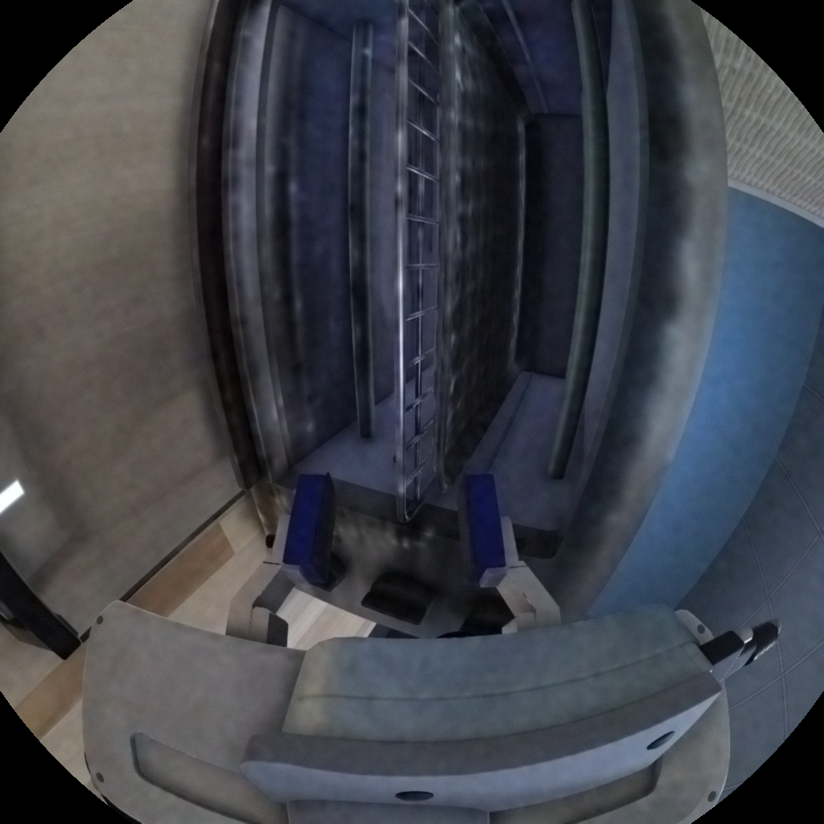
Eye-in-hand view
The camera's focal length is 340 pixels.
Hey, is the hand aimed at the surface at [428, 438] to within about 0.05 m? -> No
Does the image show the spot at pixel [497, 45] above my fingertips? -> Yes
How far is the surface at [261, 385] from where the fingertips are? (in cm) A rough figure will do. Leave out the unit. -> 9
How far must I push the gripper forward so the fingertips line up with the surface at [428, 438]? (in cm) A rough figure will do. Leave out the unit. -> 8
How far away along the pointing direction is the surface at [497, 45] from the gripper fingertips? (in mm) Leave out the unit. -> 159
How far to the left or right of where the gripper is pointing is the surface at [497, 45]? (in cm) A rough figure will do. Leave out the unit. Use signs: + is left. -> -6
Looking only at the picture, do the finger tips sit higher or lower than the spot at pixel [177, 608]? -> Higher
